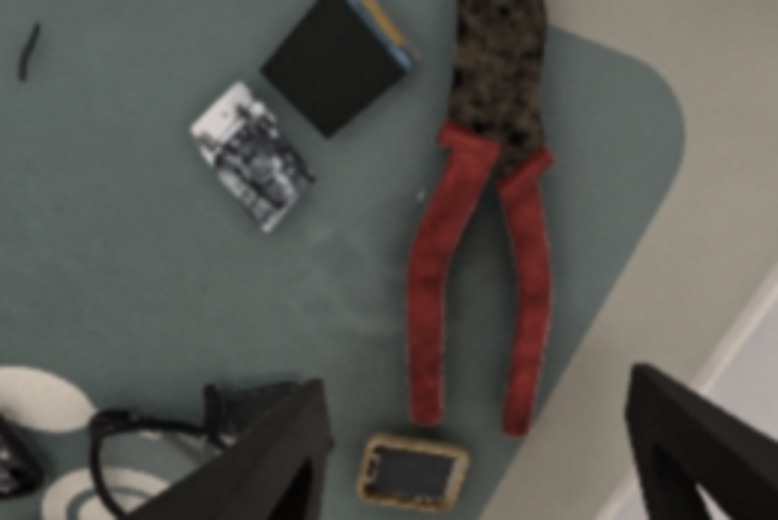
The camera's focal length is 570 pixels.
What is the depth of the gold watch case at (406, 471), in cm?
23.4
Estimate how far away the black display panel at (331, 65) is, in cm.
16.3
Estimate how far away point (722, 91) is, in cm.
17.0
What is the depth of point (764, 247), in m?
0.194
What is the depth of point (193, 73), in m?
0.167
